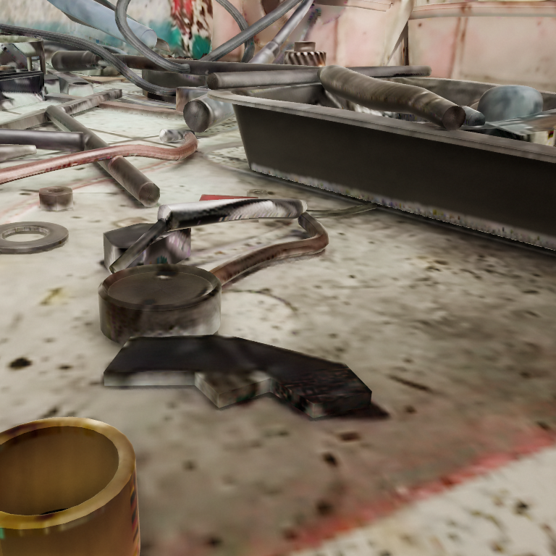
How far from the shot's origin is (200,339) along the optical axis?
0.168 m

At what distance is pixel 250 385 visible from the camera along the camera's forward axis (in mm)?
150

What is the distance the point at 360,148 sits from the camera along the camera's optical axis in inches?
11.41

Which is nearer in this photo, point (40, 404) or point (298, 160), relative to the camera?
point (40, 404)

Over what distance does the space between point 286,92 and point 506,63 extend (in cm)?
21.1

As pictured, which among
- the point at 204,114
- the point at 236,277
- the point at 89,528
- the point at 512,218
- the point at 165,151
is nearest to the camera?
the point at 89,528

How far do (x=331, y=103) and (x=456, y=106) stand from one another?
15.1 cm

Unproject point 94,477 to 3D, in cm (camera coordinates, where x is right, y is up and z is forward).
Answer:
(-3.1, -3.4, 11.3)

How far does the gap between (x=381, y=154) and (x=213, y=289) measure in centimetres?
13.5

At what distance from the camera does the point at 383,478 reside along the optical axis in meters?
0.128

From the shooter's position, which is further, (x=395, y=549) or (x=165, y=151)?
(x=165, y=151)

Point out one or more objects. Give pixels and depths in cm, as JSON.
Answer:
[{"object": "black angular scrap", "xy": [300, 381], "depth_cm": 15.2}, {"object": "short dark cylinder", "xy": [129, 305], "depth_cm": 16.6}, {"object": "steel washer", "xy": [55, 239], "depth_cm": 23.4}, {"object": "curved cable", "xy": [145, 85], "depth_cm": 52.0}, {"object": "shiny curved lever", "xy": [120, 254], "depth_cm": 20.4}]

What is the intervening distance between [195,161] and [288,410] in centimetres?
24.1

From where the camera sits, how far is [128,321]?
16.7 cm

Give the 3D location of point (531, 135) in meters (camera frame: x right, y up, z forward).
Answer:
(0.095, 0.053, 0.250)

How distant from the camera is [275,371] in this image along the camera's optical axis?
155 millimetres

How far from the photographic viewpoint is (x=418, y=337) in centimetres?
18.4

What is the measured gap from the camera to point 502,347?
0.181 m
